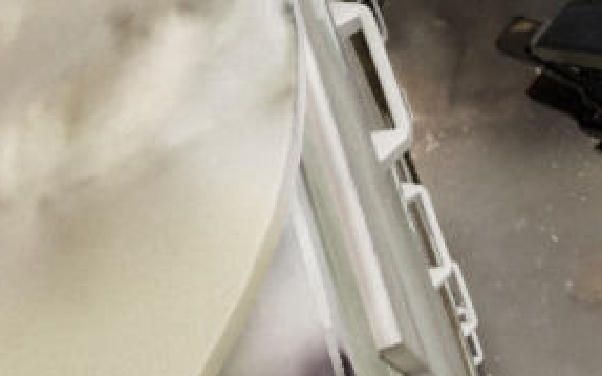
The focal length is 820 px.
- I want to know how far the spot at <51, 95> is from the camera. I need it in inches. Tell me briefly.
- 7.4in, roughly.
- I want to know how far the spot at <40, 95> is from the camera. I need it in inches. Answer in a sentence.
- That's 7.4in.
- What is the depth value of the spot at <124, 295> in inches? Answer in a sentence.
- Its depth is about 6.6in.
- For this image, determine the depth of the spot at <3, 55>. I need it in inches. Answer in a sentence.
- It's 7.7in away.
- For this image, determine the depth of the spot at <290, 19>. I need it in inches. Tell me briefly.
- Roughly 7.0in from the viewpoint.
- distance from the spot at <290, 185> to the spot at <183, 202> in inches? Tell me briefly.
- About 0.9in, straight-line.
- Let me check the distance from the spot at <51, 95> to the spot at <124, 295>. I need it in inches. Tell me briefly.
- Roughly 2.0in in a straight line.
